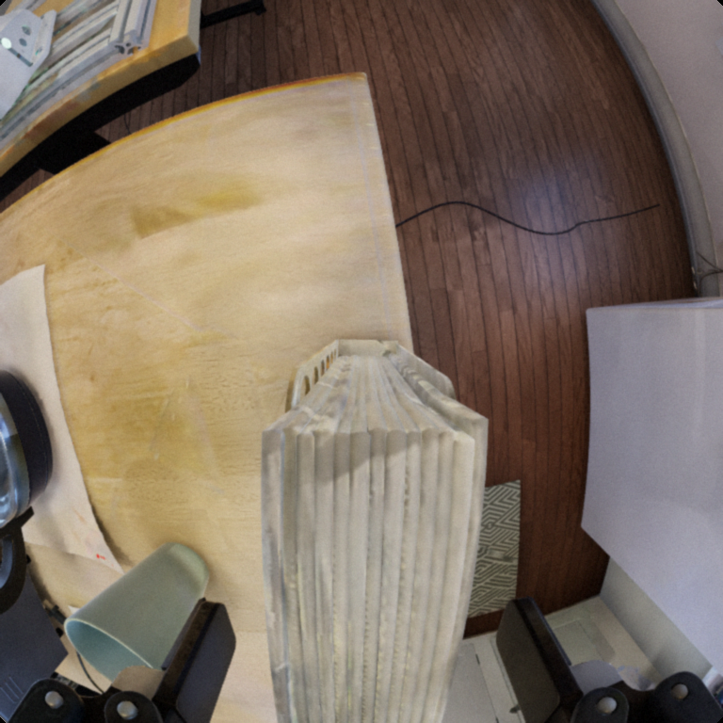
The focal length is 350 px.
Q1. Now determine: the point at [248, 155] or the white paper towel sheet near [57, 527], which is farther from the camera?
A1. white paper towel sheet near [57, 527]

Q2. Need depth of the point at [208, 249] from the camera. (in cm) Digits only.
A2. 22.1

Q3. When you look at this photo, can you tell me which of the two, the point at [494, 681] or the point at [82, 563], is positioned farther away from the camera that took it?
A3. point at [494, 681]

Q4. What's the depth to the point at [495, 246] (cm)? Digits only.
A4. 105.3

